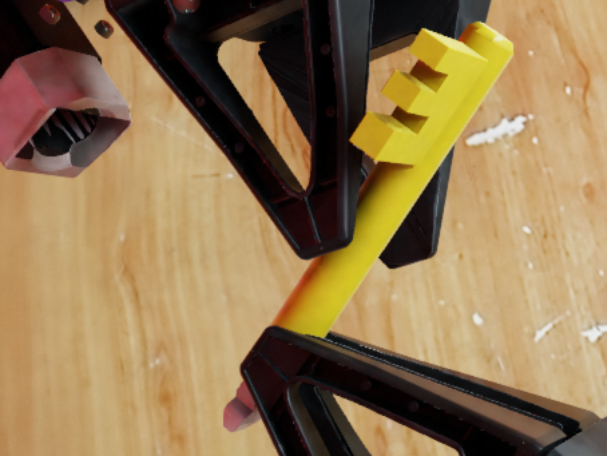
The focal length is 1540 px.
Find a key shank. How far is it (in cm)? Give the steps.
Pixel: (457, 76)
Opposite edges: (278, 326), (480, 22)
Size in the image = sqrt((480 - 278)^2 + (326 - 22)^2) = 365 px
Actual size: about 8.8 cm
Distance = focal length * actual size / size in the image = 1540 * 8.8 / 365 = 37.1 cm
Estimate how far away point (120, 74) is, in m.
0.67
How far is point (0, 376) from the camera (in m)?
0.59
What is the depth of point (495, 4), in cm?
69.6
